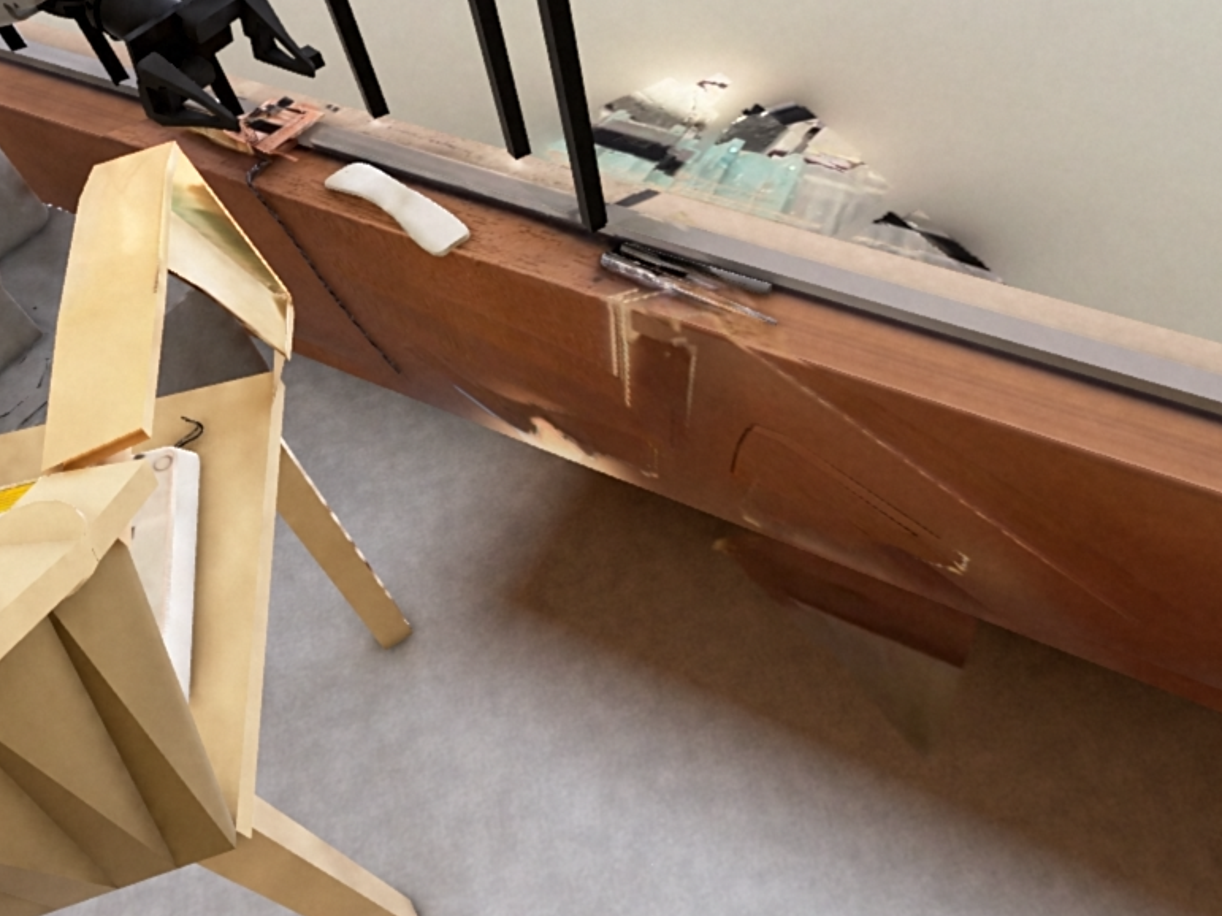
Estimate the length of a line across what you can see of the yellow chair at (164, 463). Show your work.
Real size ≈ 42.3 cm
Edges: (164, 144), (164, 872)
Apparent size = 872 - 144 = 728 px
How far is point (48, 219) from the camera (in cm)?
117.5
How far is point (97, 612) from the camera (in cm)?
39.7
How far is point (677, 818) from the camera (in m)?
0.913
